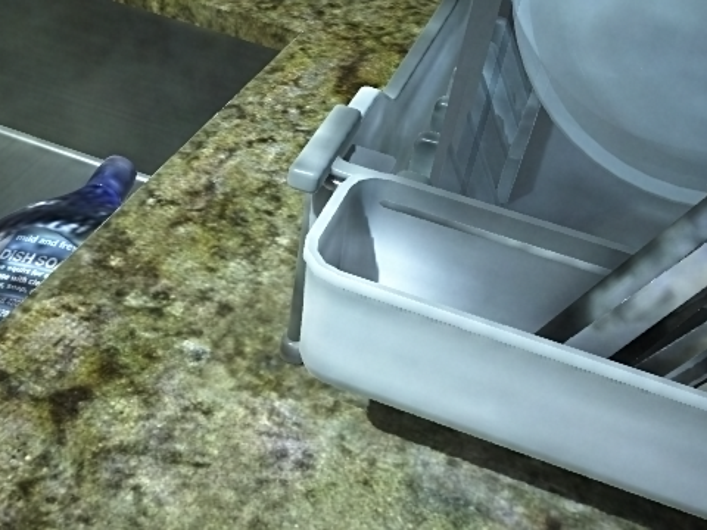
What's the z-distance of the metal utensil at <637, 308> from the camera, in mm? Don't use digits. Two hundred twenty-three millimetres.
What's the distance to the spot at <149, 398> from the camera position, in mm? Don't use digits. Three hundred one millimetres.
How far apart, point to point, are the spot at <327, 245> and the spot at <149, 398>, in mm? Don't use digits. One hundred millimetres.
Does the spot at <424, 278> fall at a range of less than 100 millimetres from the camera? Nope.
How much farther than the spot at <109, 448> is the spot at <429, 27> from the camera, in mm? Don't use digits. One hundred eleven millimetres.
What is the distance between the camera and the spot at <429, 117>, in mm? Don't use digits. Four hundred thirteen millimetres.
